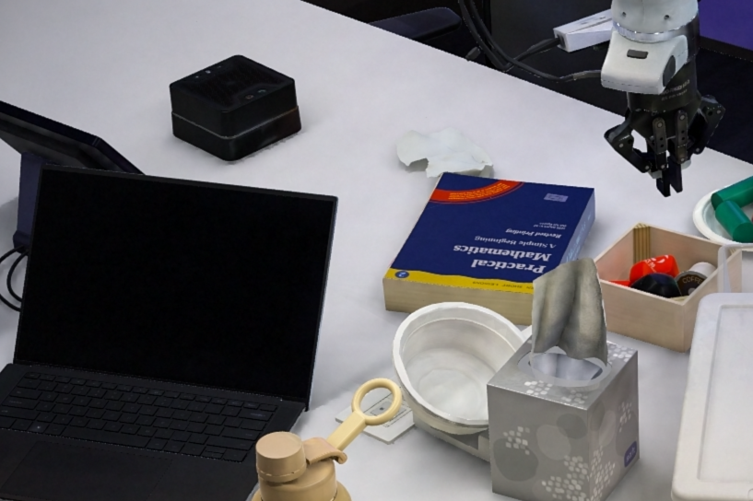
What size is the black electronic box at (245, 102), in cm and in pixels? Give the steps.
Real size ≈ 17.1 cm
Endpoints: (173, 135), (294, 81)
Apparent size = sqrt((294 - 173)^2 + (135 - 81)^2) = 133 px
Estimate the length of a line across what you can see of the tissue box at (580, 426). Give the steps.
Real size ≈ 15.6 cm
Endpoints: (488, 428), (638, 426)
Apparent size = sqrt((638 - 488)^2 + (428 - 426)^2) = 150 px
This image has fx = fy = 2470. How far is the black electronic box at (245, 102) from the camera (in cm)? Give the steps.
Depth = focal length * real size / apparent size = 2470 * 17.1 / 133 = 317.6 cm
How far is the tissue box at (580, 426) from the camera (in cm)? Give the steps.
Depth = focal length * real size / apparent size = 2470 * 15.6 / 150 = 256.9 cm
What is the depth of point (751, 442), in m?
2.291
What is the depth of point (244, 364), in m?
2.601
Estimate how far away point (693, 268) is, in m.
2.707
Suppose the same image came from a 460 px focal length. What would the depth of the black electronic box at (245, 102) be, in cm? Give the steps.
Depth = focal length * real size / apparent size = 460 * 17.1 / 133 = 59.1 cm
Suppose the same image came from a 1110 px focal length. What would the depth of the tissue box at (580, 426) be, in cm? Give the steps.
Depth = focal length * real size / apparent size = 1110 * 15.6 / 150 = 115.4 cm
